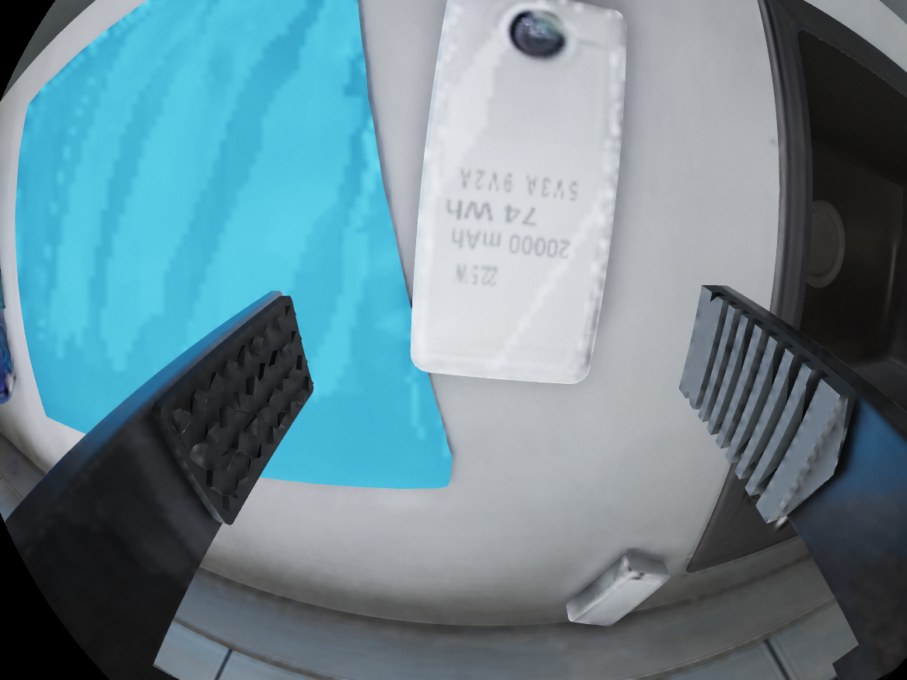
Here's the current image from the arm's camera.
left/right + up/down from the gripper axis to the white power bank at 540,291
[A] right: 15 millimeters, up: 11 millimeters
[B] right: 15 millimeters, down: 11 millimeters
B
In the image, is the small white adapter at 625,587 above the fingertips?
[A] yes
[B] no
B
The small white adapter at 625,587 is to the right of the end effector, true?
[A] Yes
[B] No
A
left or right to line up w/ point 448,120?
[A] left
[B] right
A
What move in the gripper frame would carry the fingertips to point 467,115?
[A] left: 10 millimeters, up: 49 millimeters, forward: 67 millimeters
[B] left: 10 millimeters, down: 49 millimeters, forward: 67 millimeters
A
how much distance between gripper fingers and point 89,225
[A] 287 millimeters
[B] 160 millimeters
A
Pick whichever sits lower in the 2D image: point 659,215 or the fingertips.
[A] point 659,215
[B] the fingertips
B
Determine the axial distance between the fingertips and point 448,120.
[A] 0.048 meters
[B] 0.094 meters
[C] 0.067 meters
C
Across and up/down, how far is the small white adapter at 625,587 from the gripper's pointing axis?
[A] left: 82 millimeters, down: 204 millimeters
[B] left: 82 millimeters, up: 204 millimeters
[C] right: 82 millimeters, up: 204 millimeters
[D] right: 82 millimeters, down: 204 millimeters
D
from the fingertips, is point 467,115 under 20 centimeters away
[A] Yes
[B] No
A
